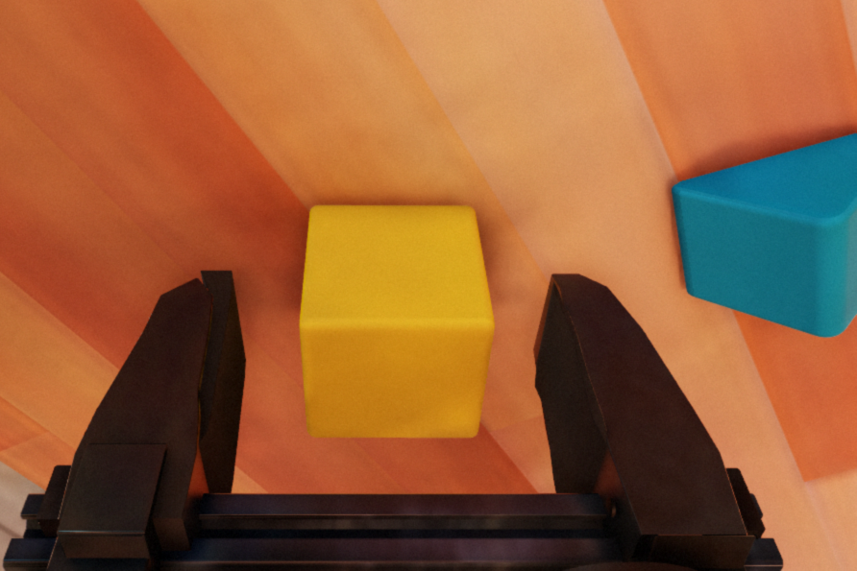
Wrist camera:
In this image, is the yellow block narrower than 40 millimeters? yes
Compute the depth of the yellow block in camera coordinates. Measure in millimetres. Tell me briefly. It's 121 millimeters away.
